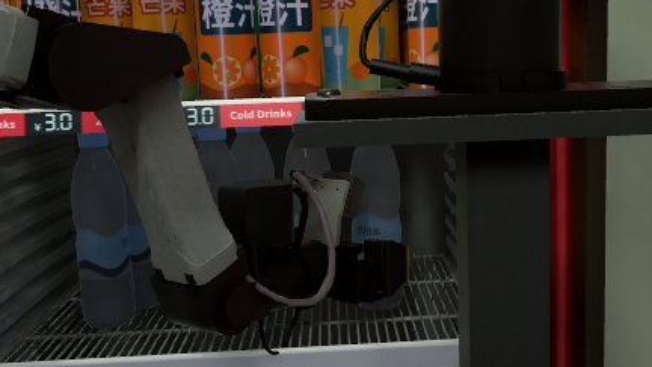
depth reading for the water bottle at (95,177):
93.0 cm
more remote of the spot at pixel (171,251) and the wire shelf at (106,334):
The wire shelf at (106,334)
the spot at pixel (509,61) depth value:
41.0 cm
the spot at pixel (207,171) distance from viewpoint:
94.7 cm
